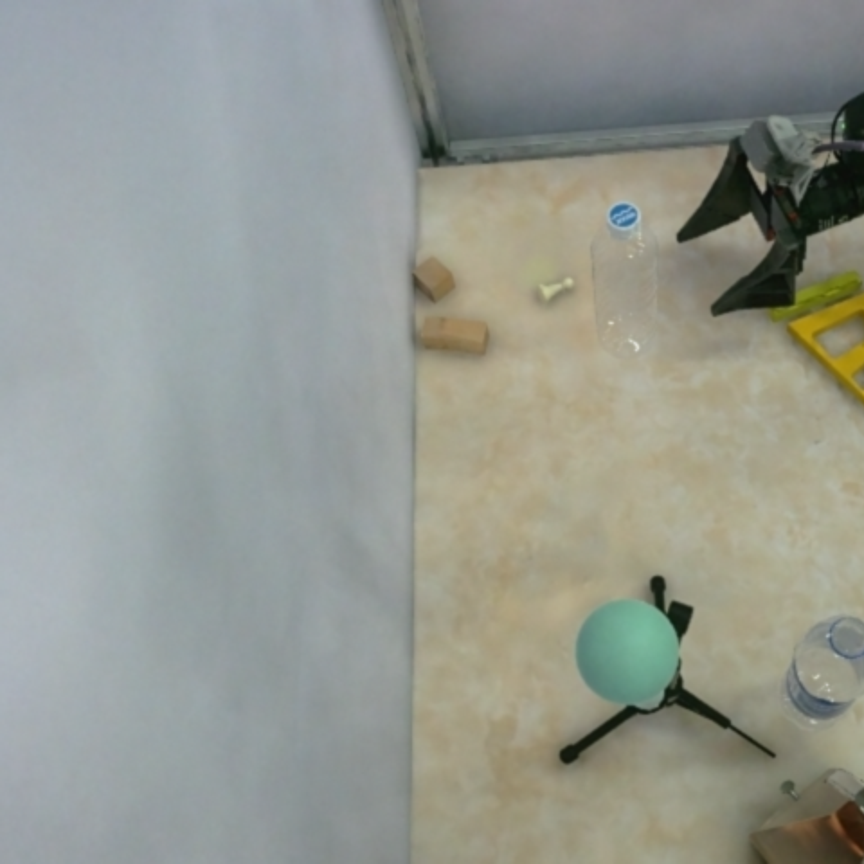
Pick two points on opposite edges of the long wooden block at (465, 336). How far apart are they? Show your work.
Actual size: about 6.9 cm
Opposite edges: (423, 332), (489, 339)
Size in pixels = sqrt((489 - 423)^2 + (339 - 332)^2) = 66 px
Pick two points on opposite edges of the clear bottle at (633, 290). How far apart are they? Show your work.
Actual size: about 5.9 cm
Opposite edges: (594, 292), (656, 289)
Size in pixels = sqrt((656 - 594)^2 + (292 - 289)^2) = 62 px
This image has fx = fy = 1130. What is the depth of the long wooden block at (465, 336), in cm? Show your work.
Distance = focal length * actual size / size in pixels = 1130 * 6.9 / 66 = 118.1 cm
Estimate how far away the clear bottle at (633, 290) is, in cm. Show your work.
Distance = focal length * actual size / size in pixels = 1130 * 5.9 / 62 = 107.5 cm
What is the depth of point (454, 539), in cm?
109.9
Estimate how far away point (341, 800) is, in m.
0.76
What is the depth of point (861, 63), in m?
1.28
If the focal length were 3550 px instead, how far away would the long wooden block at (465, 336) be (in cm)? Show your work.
Distance = focal length * actual size / size in pixels = 3550 * 6.9 / 66 = 371.1 cm
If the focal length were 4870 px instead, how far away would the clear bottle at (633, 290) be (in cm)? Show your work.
Distance = focal length * actual size / size in pixels = 4870 * 5.9 / 62 = 463.4 cm
